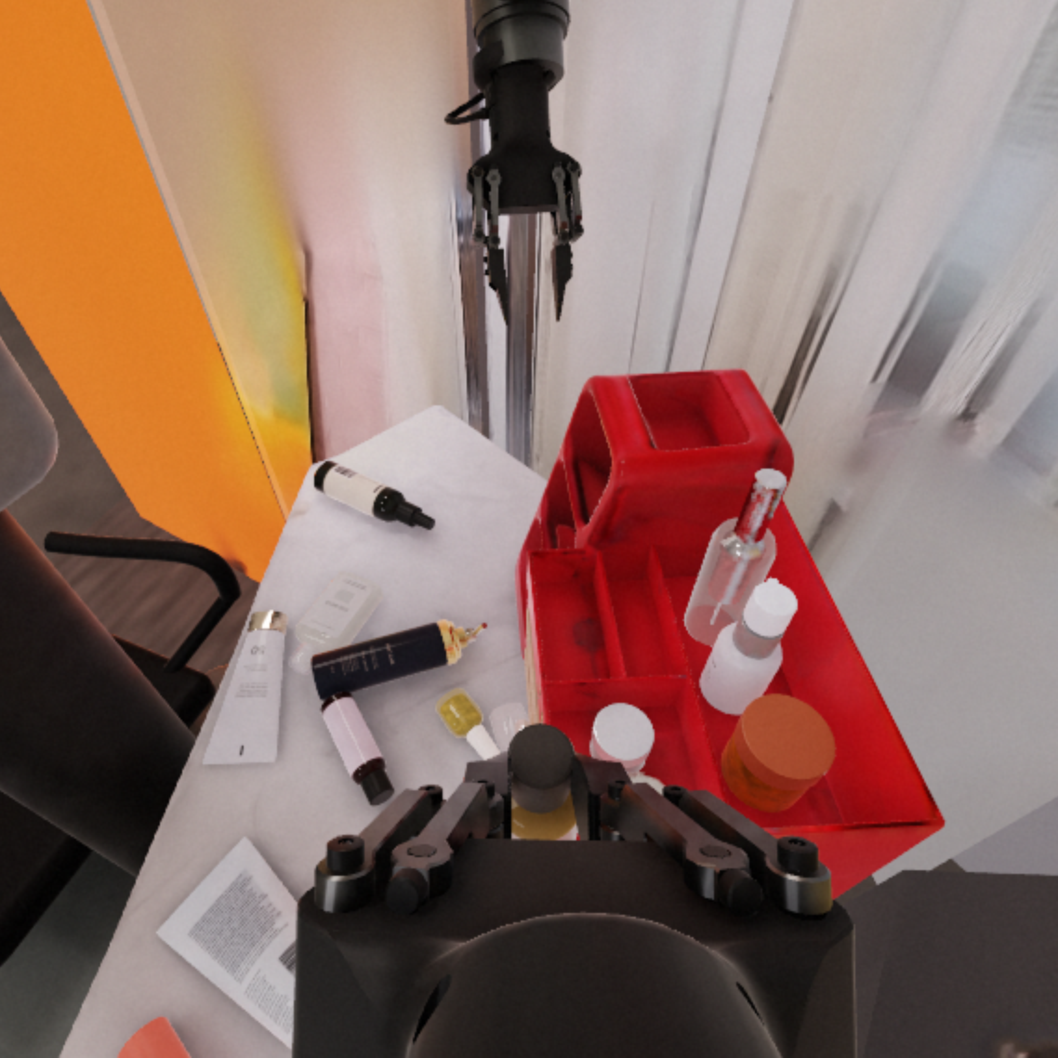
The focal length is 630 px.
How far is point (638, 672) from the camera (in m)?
0.43
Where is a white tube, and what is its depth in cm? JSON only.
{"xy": [240, 724], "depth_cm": 55.4}
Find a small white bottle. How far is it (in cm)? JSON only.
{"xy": [744, 677], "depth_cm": 37.5}
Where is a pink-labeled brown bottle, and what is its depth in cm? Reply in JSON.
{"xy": [335, 711], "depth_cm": 54.1}
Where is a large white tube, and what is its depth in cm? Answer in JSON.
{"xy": [257, 939], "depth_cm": 42.9}
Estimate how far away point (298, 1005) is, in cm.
10.1
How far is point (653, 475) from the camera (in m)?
0.42
